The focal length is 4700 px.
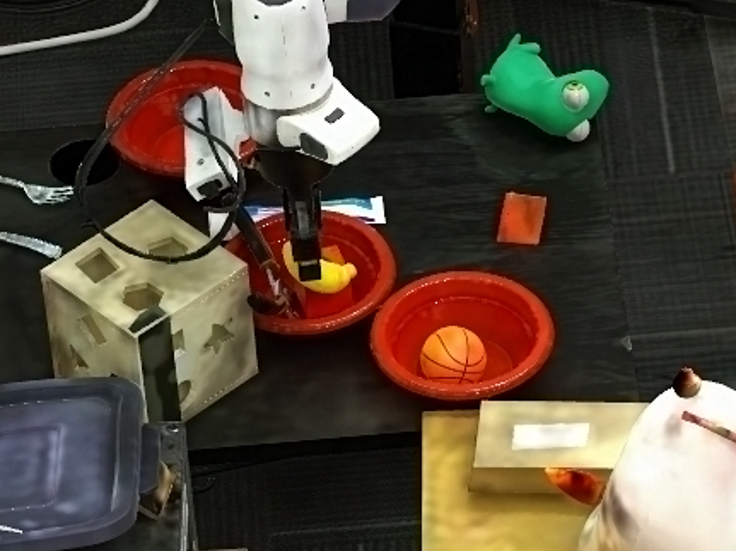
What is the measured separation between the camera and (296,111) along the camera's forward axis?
4.324m

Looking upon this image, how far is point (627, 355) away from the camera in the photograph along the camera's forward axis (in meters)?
4.530

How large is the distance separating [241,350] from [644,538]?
537mm

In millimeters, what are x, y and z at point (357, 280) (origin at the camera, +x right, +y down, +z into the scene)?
(-10, 5, 4613)

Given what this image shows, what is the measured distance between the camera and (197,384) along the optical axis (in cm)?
448.2

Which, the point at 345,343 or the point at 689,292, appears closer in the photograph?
the point at 345,343

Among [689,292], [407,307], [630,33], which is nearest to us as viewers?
[407,307]

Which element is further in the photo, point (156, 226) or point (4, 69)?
point (4, 69)

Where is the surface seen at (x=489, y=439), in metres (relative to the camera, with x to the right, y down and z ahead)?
(0.112, 0.152, 4.352)

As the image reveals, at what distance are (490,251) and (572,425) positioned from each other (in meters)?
0.344

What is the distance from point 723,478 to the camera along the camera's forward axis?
4.117 metres

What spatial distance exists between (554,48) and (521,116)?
128.4 cm

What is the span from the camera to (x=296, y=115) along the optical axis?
170.31 inches

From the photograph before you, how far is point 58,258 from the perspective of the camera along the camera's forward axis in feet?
15.367

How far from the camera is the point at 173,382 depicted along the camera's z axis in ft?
14.610

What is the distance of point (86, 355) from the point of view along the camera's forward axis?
4483 mm

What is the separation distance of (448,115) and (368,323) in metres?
0.322
